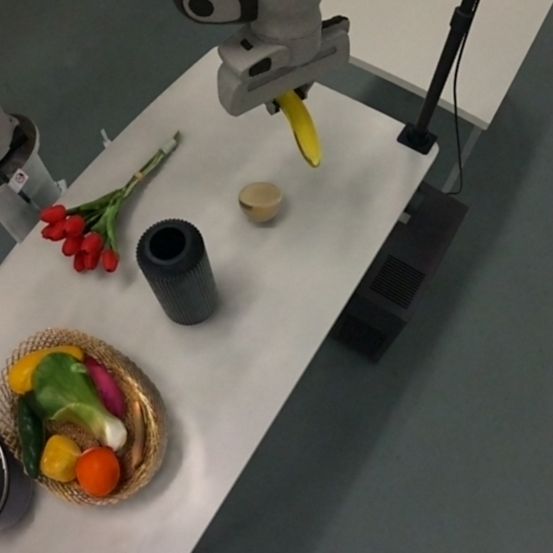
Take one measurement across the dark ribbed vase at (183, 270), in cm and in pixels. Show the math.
True size ≈ 9.6 cm
Edge pixels: (146, 281), (210, 263)
Apparent size = √((210 - 146)² + (281 - 263)²) = 66 px
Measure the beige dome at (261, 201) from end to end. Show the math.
True size ≈ 7.6 cm
Edge pixels: (238, 201), (281, 201)
Apparent size = 281 - 238 = 43 px
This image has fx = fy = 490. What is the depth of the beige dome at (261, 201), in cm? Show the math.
Distance from the camera = focal length · true size / apparent size = 490 · 7.6 / 43 = 86.6 cm
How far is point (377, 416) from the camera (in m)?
1.52
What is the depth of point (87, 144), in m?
1.79
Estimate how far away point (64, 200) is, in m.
0.85
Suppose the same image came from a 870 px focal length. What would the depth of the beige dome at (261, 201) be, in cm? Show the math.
Distance from the camera = focal length · true size / apparent size = 870 · 7.6 / 43 = 153.8 cm
